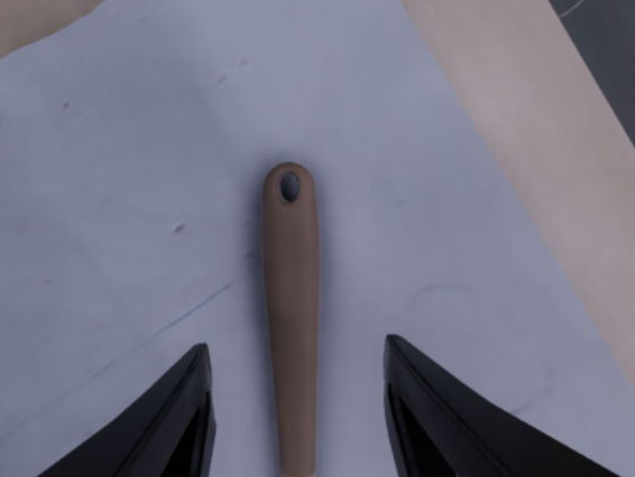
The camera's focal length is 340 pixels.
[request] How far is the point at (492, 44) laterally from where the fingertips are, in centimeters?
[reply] Right by 10.4 centimeters
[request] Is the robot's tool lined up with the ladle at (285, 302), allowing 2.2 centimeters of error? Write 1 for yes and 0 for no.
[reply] 1
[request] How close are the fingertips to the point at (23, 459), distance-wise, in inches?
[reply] About 5.7 inches
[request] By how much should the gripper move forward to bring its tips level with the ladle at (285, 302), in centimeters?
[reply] About 3.8 centimeters
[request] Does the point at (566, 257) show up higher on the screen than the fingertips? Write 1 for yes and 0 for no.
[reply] 1
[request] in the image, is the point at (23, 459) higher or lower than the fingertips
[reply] Lower
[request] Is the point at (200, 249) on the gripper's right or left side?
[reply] Left
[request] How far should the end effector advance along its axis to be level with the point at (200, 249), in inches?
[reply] About 2.4 inches
